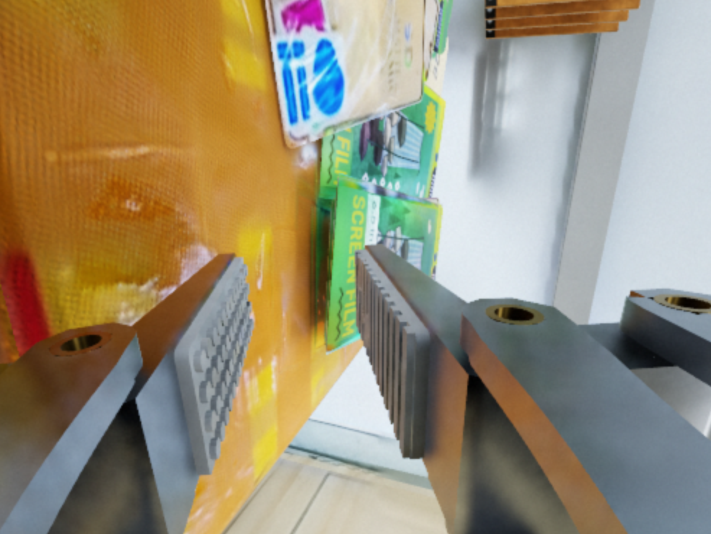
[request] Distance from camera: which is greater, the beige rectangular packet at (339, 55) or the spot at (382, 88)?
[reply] The spot at (382, 88)
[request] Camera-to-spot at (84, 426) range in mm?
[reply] 27 mm
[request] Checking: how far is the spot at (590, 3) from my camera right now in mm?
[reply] 589 mm
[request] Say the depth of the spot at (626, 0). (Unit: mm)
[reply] 578 mm
